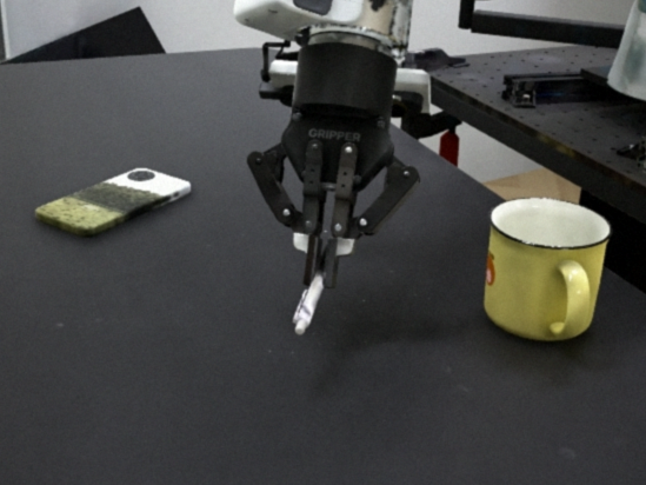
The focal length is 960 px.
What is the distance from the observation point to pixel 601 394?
683 mm

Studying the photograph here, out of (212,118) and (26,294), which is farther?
(212,118)

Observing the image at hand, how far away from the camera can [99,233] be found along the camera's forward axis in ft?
2.947

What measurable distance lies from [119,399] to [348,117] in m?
0.259

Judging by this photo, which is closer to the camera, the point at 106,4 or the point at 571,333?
the point at 571,333

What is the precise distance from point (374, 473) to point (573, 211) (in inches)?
11.83

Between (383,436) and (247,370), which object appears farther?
(247,370)

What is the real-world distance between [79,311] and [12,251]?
0.134m

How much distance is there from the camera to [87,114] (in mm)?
1219

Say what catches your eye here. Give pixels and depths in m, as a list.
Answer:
- yellow enamel mug [520, 276]: 0.724 m

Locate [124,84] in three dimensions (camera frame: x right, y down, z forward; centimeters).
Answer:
(-28.0, -22.3, 134.7)

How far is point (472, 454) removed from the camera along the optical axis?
0.617m

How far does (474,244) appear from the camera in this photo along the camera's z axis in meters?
0.905

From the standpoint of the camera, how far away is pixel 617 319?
0.783 meters

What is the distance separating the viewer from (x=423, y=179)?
1052mm

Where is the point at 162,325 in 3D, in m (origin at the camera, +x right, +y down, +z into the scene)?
(-0.125, 0.065, 0.751)

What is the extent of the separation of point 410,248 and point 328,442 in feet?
0.998

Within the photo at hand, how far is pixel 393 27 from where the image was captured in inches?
27.25
